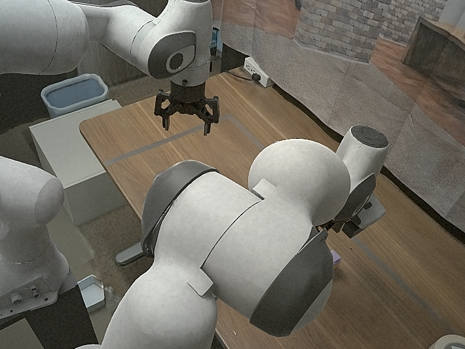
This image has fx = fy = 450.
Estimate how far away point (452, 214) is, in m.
1.189
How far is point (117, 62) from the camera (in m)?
2.814
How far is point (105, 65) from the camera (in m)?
2.778
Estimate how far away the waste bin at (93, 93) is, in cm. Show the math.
Physical span: about 33.9 cm
Opposite edges: (44, 104), (104, 84)
Apparent span = sqrt((104 - 44)^2 + (104 - 84)^2) = 63 px
Distance = focal length * physical span / apparent span = 450 * 33.9 / 63 = 242.1 cm
